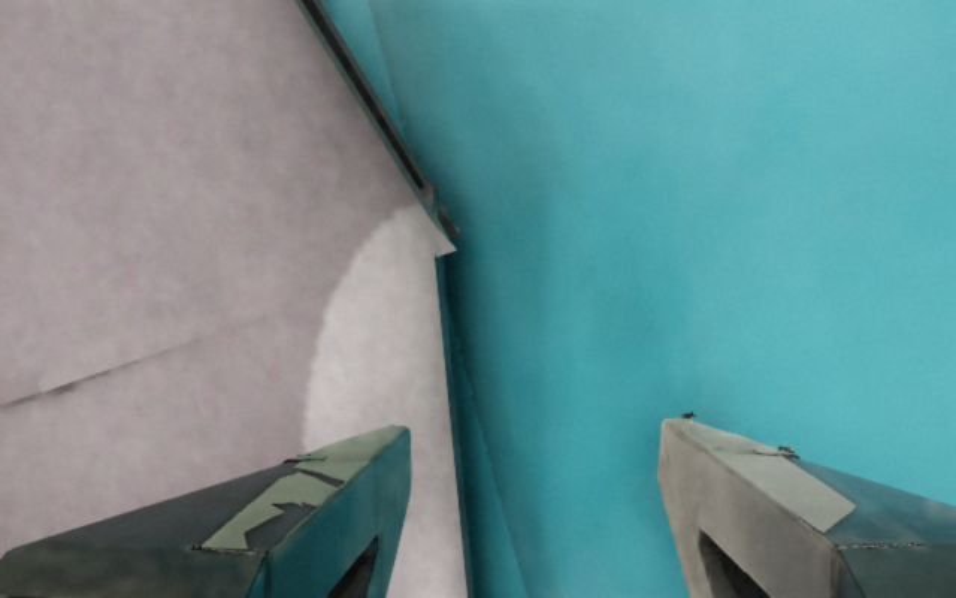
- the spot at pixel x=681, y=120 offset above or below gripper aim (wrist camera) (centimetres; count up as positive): 4
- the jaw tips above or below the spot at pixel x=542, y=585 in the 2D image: above
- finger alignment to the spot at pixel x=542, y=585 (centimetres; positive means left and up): [0, -4]
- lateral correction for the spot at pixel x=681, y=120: right
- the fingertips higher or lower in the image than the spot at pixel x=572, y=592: higher
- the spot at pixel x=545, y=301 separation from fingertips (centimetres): 4
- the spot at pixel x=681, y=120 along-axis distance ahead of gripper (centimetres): 6
